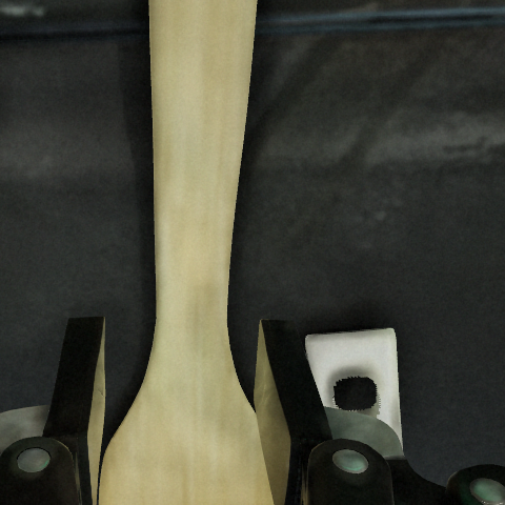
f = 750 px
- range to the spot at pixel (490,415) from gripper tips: 119 mm
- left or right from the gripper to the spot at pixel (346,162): right
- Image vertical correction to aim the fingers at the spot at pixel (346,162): up
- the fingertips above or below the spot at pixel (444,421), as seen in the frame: above
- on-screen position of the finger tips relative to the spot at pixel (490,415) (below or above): above
